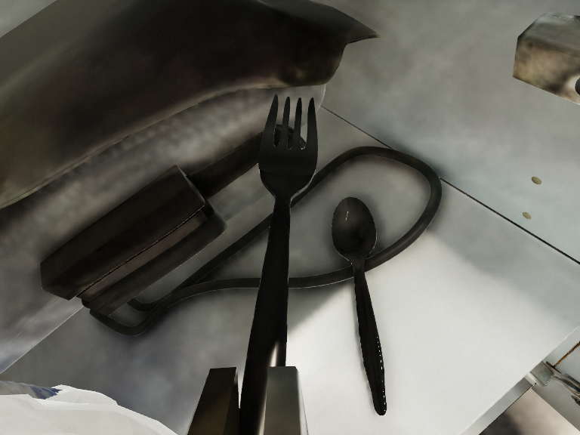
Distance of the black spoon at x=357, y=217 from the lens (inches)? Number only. 9.7
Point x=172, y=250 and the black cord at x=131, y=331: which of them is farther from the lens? black cord at x=131, y=331
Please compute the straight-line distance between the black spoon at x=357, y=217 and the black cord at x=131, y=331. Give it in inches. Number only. 7.6
